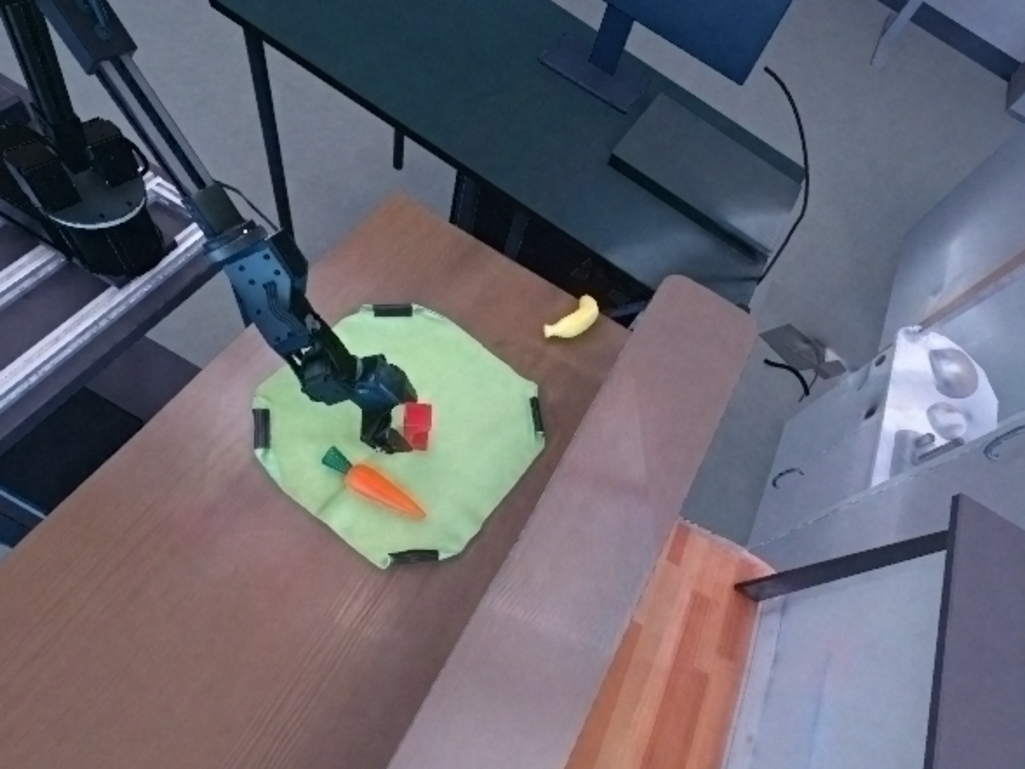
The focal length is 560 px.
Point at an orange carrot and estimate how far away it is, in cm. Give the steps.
Position in the image: (364, 475)
Endpoints: (325, 454), (421, 518)
Apparent span = √((421 - 325)² + (518 - 454)²) = 115 px
Actual span ≈ 12.1 cm
Depth = focal length × actual span / apparent span = 560 × 12.1 / 115 = 58.9 cm
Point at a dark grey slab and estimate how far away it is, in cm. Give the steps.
Position in the image: (712, 169)
Endpoints: (631, 126), (783, 227)
Apparent span = √((783 - 631)² + (227 - 126)²) = 182 px
Actual span ≈ 35.9 cm
Depth = focal length × actual span / apparent span = 560 × 35.9 / 182 = 110.5 cm
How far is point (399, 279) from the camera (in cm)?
73.9
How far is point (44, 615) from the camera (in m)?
0.49
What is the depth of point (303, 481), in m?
0.60
